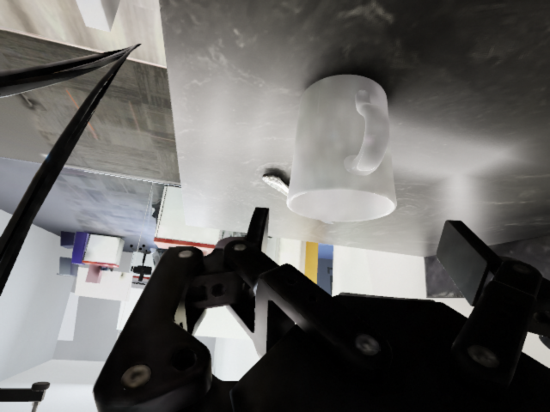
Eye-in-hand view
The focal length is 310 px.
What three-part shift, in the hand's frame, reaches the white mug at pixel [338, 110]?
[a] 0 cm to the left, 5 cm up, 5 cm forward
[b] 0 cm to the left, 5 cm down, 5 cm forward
a
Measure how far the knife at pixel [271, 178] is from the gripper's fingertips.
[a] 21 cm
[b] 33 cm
a
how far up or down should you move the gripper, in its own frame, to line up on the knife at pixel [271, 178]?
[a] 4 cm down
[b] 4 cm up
a
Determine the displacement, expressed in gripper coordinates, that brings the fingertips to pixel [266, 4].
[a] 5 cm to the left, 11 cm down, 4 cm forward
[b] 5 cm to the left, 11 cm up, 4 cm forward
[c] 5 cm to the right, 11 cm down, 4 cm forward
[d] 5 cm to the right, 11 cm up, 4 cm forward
b
